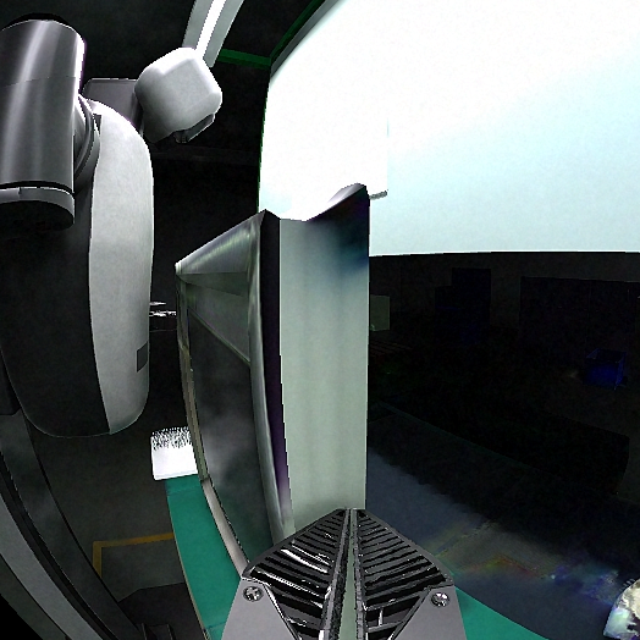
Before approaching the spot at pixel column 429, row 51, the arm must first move 3.4 in right and 14.8 in up.
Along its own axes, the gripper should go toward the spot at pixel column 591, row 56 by 7.7 in right and 11.2 in up.
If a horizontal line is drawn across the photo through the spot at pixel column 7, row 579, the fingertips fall above it.
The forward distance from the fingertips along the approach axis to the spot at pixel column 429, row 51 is 9.1 in.
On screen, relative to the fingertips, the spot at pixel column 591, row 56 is higher.
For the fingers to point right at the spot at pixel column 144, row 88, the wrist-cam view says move up.
